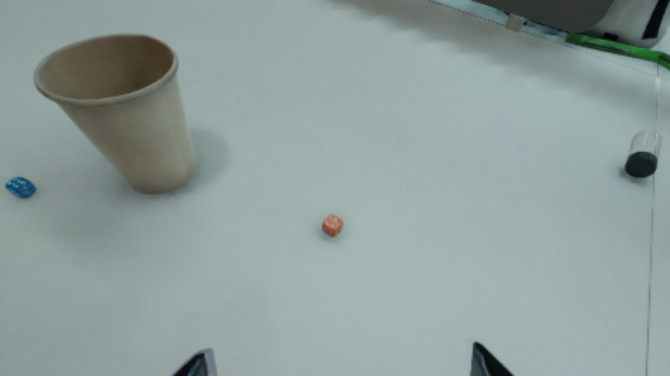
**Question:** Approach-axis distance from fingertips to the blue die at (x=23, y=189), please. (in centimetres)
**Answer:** In the pointing direction, the distance still to close between the jaws and the blue die at (x=23, y=189) is 16.4 cm.

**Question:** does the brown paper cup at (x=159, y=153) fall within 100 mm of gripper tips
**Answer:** no

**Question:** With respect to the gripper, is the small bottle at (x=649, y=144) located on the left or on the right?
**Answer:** To bring the tool in line with the small bottle at (x=649, y=144), nudge it right.

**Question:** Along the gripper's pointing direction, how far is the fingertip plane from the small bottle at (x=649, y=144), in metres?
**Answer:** In the gripper's forward direction, the gap from the tips to the small bottle at (x=649, y=144) measures 0.247 m.

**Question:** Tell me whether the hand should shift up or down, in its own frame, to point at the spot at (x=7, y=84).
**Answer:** For pointing at the spot at (x=7, y=84), the required vertical shift in the gripper's own frame is up.

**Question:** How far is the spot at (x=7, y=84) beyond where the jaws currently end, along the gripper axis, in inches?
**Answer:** The forward distance from the fingertips along the gripper's axis to the spot at (x=7, y=84) is 11.2 in.

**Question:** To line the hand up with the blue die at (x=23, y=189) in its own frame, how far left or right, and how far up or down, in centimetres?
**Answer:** In the gripper's own frame, pointing the fingers straight at the blue die at (x=23, y=189) calls for a shift of 23.5 cm left and 1.7 cm down.

